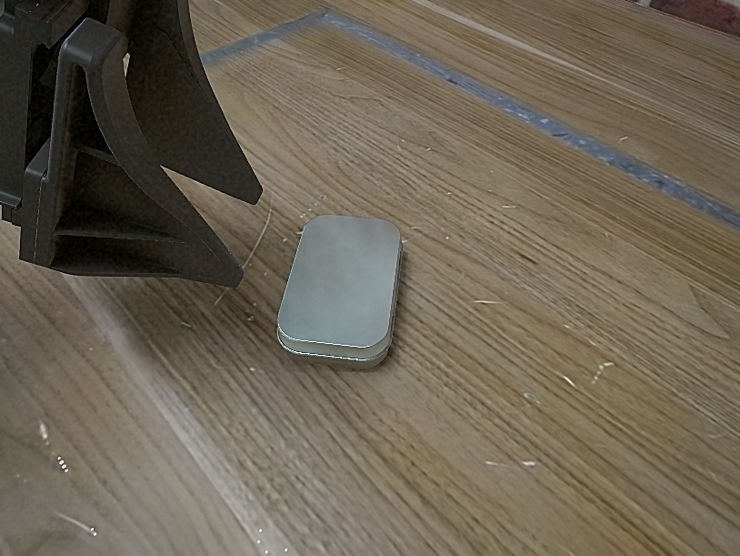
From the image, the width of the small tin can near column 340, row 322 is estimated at 61 millimeters.
